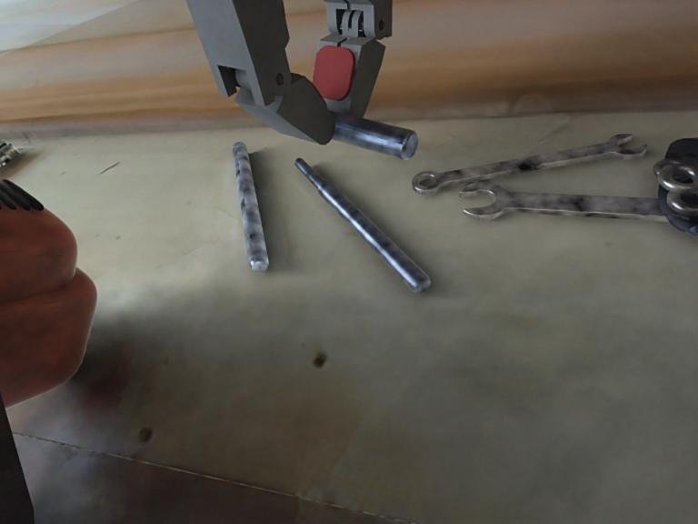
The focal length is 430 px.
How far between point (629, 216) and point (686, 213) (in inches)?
1.01

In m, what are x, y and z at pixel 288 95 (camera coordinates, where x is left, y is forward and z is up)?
(0.032, 0.225, 0.087)

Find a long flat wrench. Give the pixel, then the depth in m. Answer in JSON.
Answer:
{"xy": [642, 211], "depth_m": 0.242}

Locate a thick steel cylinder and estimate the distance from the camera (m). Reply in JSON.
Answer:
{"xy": [359, 129], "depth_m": 0.256}

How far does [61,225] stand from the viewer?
0.211 metres

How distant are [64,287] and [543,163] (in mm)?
289

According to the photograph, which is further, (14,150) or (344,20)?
(14,150)

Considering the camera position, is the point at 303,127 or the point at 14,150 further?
the point at 14,150

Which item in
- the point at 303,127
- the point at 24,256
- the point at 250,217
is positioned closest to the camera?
the point at 24,256

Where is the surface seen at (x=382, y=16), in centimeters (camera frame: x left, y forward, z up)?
(-2.0, 26.1, 15.0)

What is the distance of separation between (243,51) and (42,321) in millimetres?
160

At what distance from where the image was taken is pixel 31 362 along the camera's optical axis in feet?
0.695

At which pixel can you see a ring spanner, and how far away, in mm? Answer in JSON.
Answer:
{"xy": [462, 178], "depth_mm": 287}

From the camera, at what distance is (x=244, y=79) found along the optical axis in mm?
220

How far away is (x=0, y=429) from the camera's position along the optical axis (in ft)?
0.412

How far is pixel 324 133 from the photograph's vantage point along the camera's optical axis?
259mm

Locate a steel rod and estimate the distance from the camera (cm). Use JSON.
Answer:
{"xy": [417, 275], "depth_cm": 23.4}

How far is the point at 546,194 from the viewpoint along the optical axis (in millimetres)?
264

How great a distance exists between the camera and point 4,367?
20.0 centimetres

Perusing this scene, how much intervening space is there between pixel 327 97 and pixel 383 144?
57 millimetres

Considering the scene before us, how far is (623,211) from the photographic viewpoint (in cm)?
24.4
